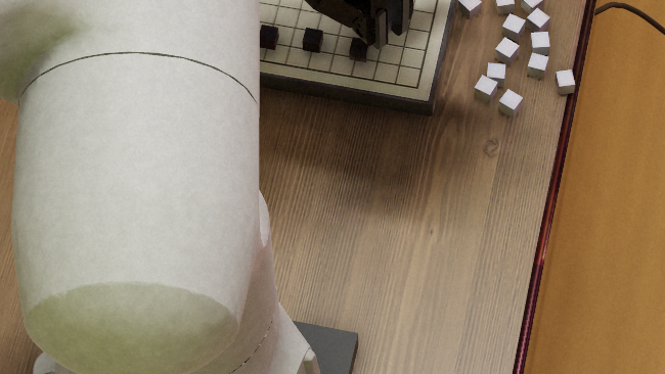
1. nearer the camera? the surface at (547, 268) or the surface at (326, 134)
Tell me briefly.
Looks like the surface at (326, 134).
2. Give me the depth of the surface at (275, 92). Give it in feet. Tell me briefly.
The surface at (275, 92) sits about 5.0 feet away.
3. Who's closer to the camera, the surface at (51, 318) or the surface at (321, 336)? Tell me briefly.
The surface at (51, 318) is the nearer one.
4. What is the depth value of the surface at (269, 101) (feet)? Tell me briefly.
4.9 feet, roughly.
5. Give me the range from the camera to the surface at (441, 245). Give it in feet. Tell me briefly.
Estimated at 4.8 feet.
6. What's the spatial distance between the surface at (326, 134) and the surface at (441, 245) (feet)? Tell me briefly.
About 0.3 feet, straight-line.
7. The surface at (269, 101) to the surface at (547, 268), how far (feet)? Tell me briefly.
Looks like 2.7 feet.
